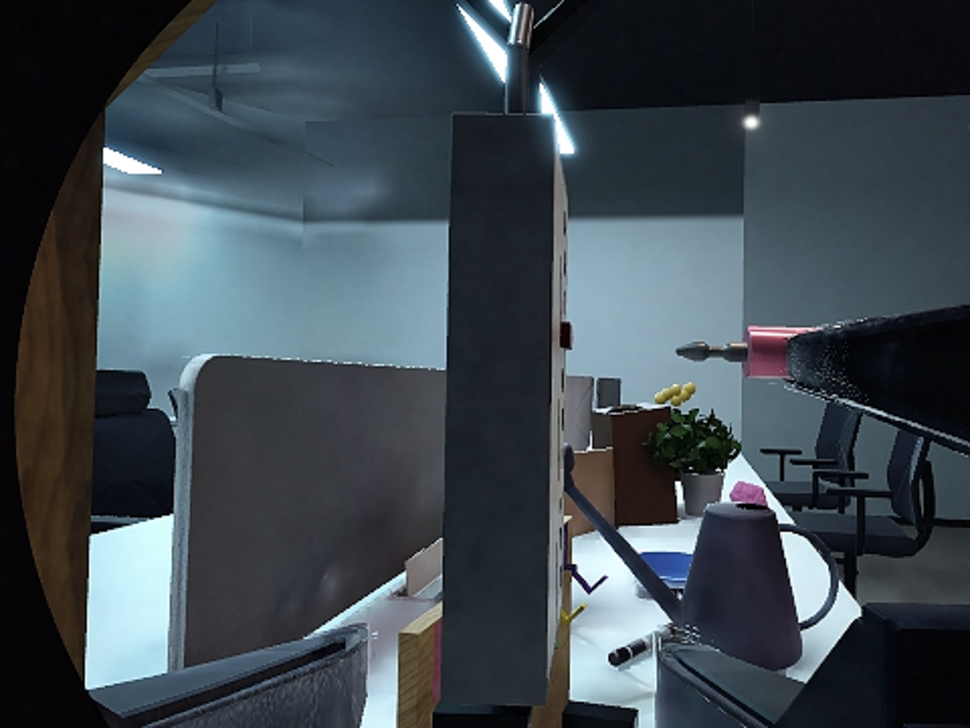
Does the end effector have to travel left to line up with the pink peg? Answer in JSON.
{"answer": false}
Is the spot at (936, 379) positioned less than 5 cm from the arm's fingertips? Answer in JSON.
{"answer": false}
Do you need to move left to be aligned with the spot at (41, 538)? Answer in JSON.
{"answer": true}
